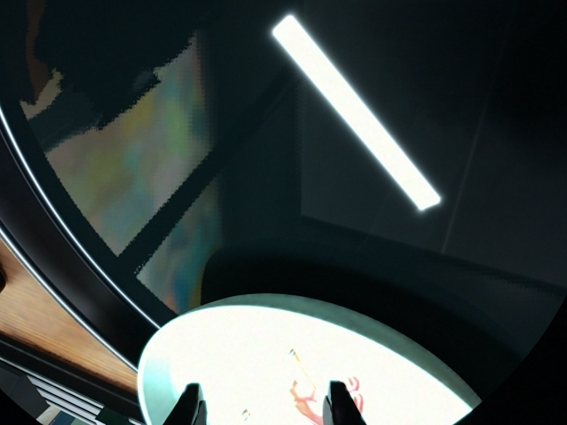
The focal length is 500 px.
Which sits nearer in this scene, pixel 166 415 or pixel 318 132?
pixel 318 132

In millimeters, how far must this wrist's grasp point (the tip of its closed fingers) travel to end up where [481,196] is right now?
81

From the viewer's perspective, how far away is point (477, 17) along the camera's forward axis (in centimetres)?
11.2

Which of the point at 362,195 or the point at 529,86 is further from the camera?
the point at 362,195

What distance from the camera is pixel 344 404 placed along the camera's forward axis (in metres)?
0.10

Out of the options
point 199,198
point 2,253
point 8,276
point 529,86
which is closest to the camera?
point 529,86

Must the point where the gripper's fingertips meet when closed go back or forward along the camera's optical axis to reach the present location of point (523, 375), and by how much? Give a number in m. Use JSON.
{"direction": "back", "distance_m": 0.096}

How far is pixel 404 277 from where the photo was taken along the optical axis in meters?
0.17

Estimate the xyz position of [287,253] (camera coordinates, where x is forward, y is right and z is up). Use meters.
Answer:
(0.191, 0.002, -0.016)

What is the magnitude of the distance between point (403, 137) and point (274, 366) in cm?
13.6

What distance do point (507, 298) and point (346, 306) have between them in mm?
60

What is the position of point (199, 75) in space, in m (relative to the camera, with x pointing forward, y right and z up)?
(0.153, -0.026, 0.042)

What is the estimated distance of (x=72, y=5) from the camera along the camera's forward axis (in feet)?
0.51

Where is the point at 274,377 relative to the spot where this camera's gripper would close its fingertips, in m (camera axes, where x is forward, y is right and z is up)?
(0.123, 0.000, -0.035)

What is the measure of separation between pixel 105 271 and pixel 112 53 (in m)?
0.14

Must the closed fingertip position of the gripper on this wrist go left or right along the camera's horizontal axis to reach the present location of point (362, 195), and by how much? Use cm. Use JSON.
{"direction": "right", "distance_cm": 2.9}

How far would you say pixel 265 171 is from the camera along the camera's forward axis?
168 mm

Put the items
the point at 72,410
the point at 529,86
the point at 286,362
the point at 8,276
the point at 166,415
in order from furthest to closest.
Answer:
the point at 72,410 > the point at 8,276 > the point at 166,415 > the point at 286,362 > the point at 529,86

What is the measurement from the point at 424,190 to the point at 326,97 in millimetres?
40

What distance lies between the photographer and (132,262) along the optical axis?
243 mm

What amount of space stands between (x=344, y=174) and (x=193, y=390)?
0.264ft

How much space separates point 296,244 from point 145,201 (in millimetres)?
68

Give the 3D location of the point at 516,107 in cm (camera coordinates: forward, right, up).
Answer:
(12.1, 5.6, 2.5)

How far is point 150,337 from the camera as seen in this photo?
10.89 inches

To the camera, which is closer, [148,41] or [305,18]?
[305,18]

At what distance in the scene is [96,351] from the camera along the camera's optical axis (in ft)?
1.15

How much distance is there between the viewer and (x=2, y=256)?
0.31 meters
